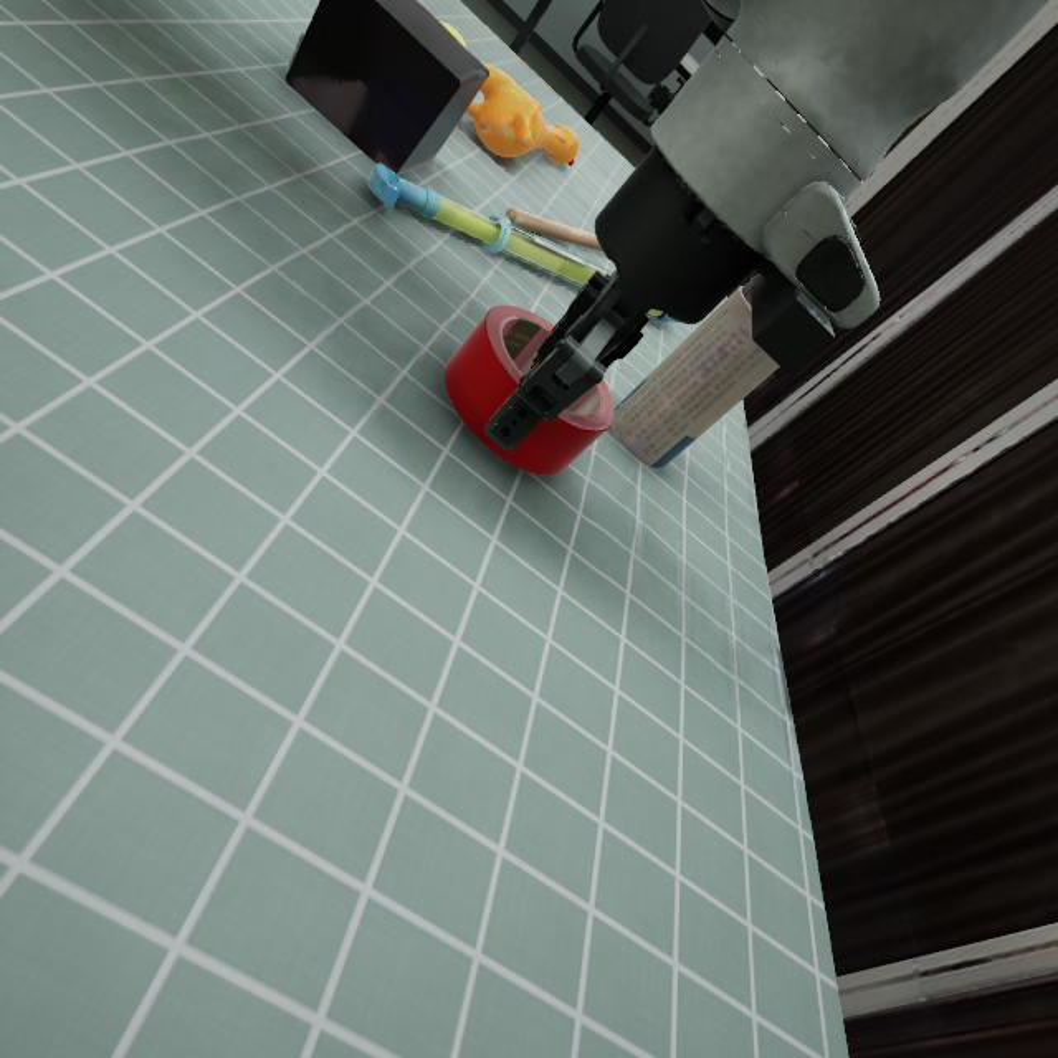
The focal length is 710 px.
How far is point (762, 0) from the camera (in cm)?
27.7
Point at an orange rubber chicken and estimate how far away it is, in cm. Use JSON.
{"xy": [506, 108], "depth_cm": 76.3}
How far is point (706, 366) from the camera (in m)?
0.520
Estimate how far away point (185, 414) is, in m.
0.314
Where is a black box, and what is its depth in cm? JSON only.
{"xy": [392, 103], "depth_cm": 56.2}
